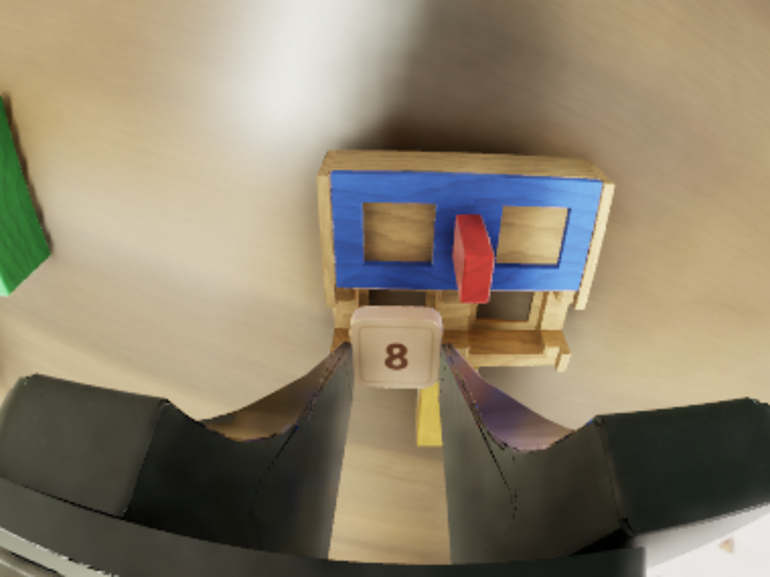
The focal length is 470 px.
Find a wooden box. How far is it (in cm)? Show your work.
Position in the image: (527, 213)
Edges: (322, 256), (595, 267)
Apparent size = √((595 − 322)² + (267 − 256)²) = 273 px
Real size ≈ 9.0 cm
Depth = focal length × real size ÷ apparent size = 470 × 9.0 ÷ 273 = 15.5 cm
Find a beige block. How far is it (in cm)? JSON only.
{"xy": [398, 339], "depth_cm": 14.0}
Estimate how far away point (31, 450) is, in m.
0.030
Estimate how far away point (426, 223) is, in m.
0.146
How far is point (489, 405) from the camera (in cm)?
8.8
